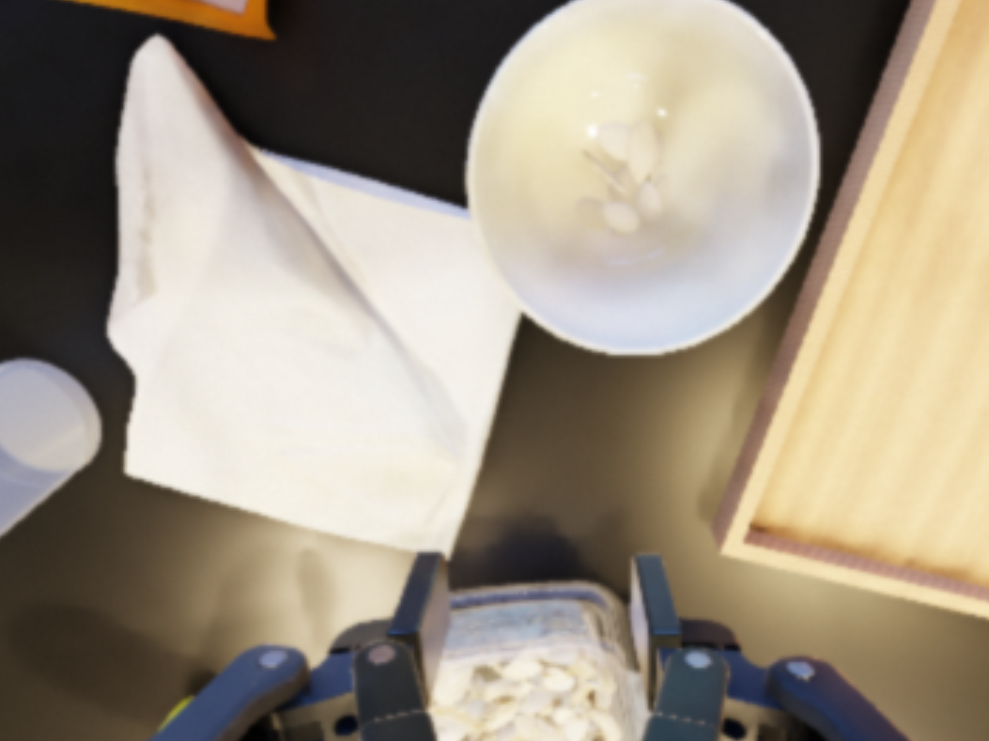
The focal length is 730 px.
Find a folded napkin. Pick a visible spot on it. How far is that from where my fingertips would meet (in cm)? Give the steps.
Where the fingertips would meet: pixel (541, 589), depth ≈ 19.0 cm
Folded napkin: pixel (319, 367), depth ≈ 33.1 cm
Forward = object depth - fingertip depth = 33.1 - 19.0 = 14.1 cm
Right of the fingertips ≈ -10.1 cm
Down from the fingertips ≈ -7.6 cm
Total distance = √(forward² + right² + down²) = √(14.1² + (-10.1)² + (-7.6)²) = 18.9 cm
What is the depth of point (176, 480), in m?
0.358
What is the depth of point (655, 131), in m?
0.288
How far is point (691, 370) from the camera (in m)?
0.333
